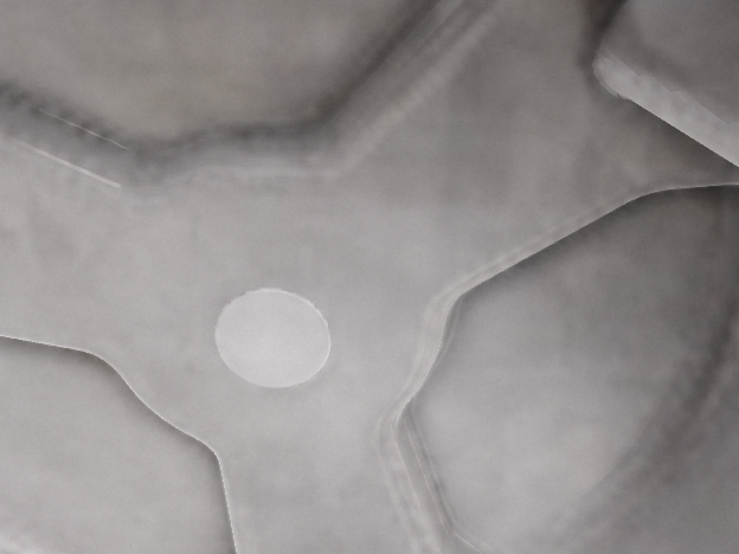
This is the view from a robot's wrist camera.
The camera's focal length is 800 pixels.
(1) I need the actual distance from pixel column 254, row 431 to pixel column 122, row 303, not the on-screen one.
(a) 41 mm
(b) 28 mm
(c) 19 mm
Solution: (a) 41 mm
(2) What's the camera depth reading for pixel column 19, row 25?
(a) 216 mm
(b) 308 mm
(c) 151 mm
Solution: (c) 151 mm
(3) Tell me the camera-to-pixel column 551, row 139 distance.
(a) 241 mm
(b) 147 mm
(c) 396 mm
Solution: (b) 147 mm
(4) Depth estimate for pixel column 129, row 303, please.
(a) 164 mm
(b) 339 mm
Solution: (a) 164 mm
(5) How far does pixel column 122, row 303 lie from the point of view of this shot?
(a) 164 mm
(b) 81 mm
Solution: (a) 164 mm
